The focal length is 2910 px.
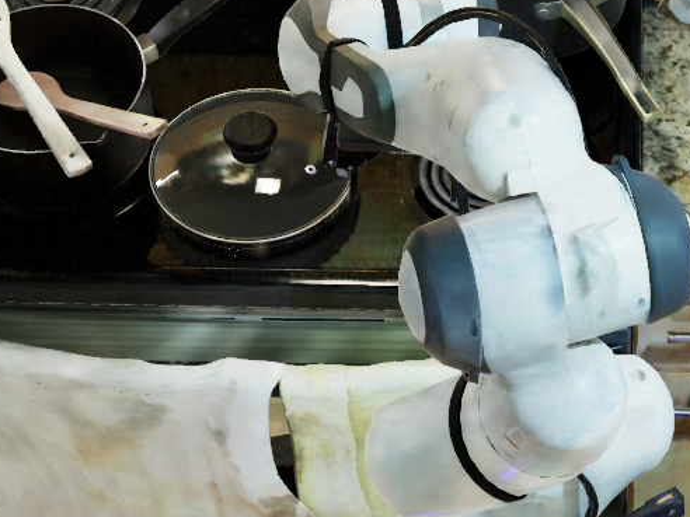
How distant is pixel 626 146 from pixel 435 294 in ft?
2.934

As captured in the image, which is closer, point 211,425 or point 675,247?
point 675,247

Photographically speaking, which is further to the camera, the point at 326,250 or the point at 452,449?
the point at 326,250

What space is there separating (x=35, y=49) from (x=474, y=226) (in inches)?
40.11

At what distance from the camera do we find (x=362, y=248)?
2.837 meters

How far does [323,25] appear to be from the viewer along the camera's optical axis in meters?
2.363

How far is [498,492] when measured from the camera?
229.1 centimetres

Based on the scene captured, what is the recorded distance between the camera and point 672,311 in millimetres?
2087

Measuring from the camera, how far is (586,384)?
2.099 metres

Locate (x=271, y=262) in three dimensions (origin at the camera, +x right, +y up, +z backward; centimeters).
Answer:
(-7.2, -0.4, -283.1)

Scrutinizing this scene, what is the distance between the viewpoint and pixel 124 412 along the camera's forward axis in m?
2.853

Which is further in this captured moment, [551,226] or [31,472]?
[31,472]

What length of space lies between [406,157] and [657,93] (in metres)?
0.297

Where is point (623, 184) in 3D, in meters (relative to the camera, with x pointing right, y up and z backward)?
(0.198, 0.053, -2.077)

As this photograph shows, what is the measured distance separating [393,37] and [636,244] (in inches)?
15.81

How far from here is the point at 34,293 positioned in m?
2.836

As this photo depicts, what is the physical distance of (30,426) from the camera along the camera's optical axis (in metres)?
2.903
